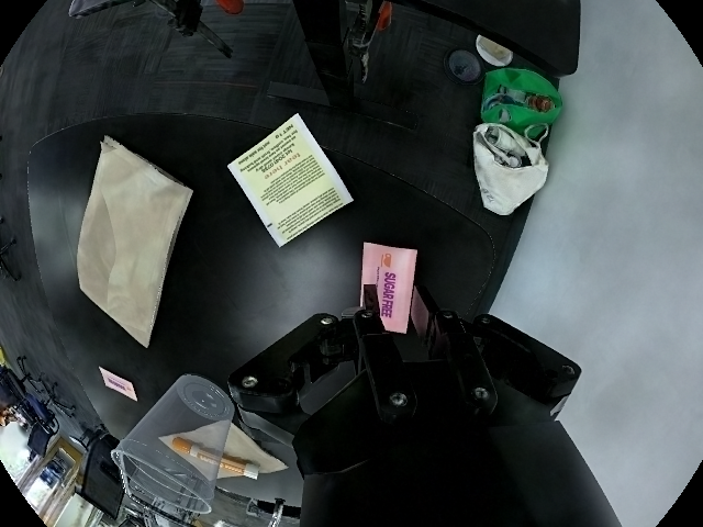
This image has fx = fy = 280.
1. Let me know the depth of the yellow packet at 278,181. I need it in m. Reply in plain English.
The z-distance from the camera to the yellow packet at 278,181 is 0.163 m.
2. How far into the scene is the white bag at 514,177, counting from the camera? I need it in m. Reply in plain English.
The distance between the lens and the white bag at 514,177 is 0.925 m.
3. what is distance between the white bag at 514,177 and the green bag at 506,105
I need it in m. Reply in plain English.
Measured in 3D, the distance from the white bag at 514,177 to the green bag at 506,105 is 0.290 m.
